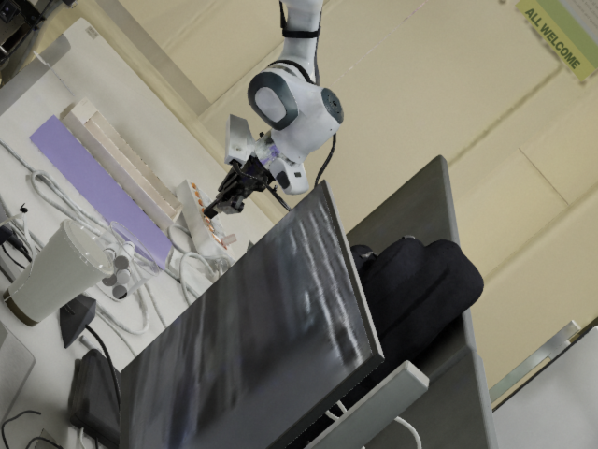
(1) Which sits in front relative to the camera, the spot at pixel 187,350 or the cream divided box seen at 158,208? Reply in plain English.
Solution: Pretty sure it's the spot at pixel 187,350.
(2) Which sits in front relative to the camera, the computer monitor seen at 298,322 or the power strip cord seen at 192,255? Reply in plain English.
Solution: Pretty sure it's the computer monitor.
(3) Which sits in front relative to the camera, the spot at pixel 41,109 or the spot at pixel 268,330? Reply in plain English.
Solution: Pretty sure it's the spot at pixel 268,330.
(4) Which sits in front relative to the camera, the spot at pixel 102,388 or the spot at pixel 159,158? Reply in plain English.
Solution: Pretty sure it's the spot at pixel 102,388.
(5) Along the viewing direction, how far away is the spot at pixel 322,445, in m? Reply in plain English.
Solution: 2.52 m from the camera.
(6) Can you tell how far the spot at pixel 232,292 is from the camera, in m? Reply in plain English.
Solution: The depth is 2.74 m.
